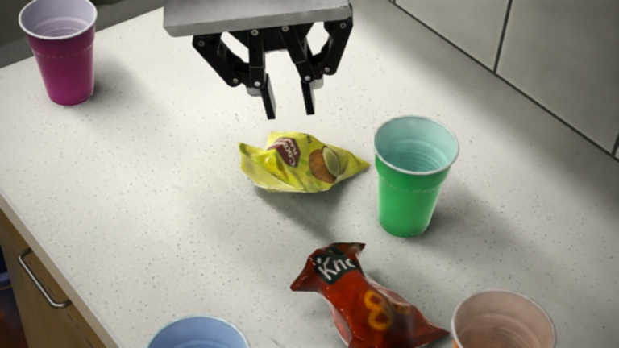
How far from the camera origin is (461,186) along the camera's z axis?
1.140 m

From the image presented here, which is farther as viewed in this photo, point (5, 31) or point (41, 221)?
point (5, 31)

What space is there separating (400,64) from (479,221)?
0.975 ft

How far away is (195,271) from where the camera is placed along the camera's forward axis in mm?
1029

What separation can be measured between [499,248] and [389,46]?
0.383 metres

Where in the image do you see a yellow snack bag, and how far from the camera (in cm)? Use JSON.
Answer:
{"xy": [298, 151], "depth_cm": 108.2}

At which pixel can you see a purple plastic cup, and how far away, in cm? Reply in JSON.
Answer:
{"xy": [53, 22], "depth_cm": 119.7}

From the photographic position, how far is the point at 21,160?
113.8 cm

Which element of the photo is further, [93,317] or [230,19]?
[93,317]

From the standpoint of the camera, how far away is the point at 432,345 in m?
0.972

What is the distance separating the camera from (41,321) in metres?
1.382

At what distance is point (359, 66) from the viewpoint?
4.257ft

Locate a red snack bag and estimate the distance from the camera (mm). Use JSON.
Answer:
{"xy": [359, 313], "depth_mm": 925}

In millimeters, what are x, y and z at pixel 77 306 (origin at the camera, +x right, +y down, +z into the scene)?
(-247, 141, 1024)

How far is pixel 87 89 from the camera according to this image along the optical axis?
1208 millimetres

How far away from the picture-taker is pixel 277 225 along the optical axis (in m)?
1.082

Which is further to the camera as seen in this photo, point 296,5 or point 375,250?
point 375,250

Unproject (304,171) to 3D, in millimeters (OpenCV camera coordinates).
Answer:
(-6, -3, 1080)

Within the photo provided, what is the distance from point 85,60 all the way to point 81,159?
0.123 metres

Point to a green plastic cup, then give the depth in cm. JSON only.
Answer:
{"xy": [401, 191], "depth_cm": 101.2}

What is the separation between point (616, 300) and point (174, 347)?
481 millimetres
